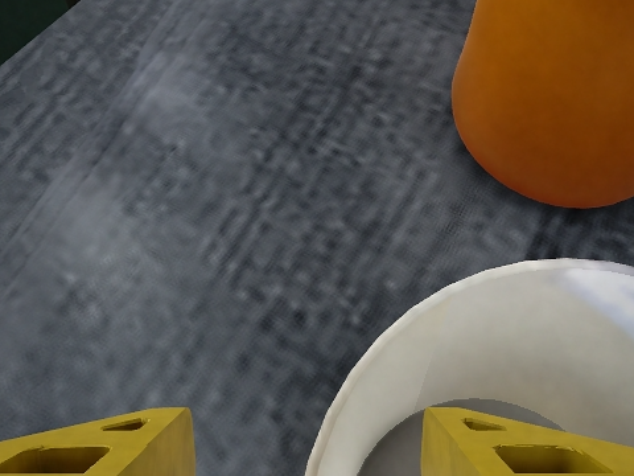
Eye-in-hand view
Please report the distance between the lens and the point at x=348, y=410. (in millimetres) Tell me briefly. Answer: Roughly 120 mm.
which is nearer, the point at x=123, y=372 or the point at x=86, y=58
Answer in a sentence. Answer: The point at x=123, y=372 is nearer the lens.
For the log: distance between the point at x=123, y=372 and the point at x=348, y=410? (in millimetres) Tell me briefly. Answer: Looks like 107 mm.
In three-dimensional space, how far apart are the point at x=20, y=208 and the point at x=130, y=258? (in millimetres) Tell me briefly. Answer: Roughly 46 mm in a straight line.
